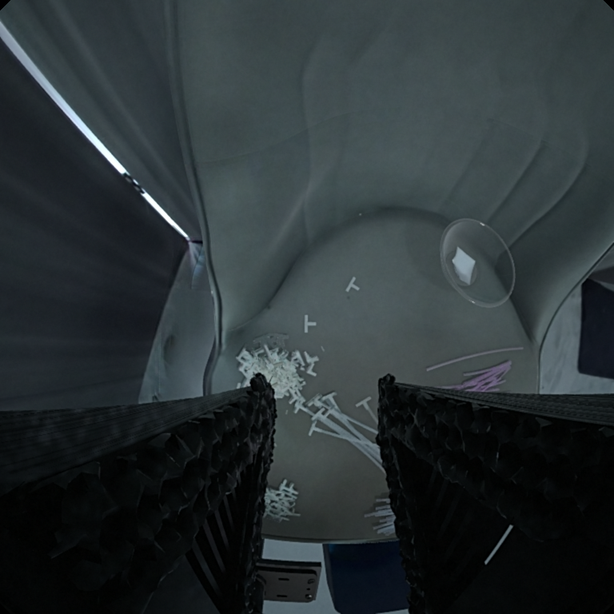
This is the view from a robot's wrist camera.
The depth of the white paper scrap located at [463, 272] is 33.5 cm.
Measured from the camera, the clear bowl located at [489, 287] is 31.8 cm away.
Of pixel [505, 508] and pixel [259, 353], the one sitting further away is pixel [259, 353].
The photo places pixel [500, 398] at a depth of 3.5 cm.
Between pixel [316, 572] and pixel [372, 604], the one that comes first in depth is pixel [316, 572].
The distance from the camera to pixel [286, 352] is 30.0 cm.
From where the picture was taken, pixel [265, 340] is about 30.8 cm away.
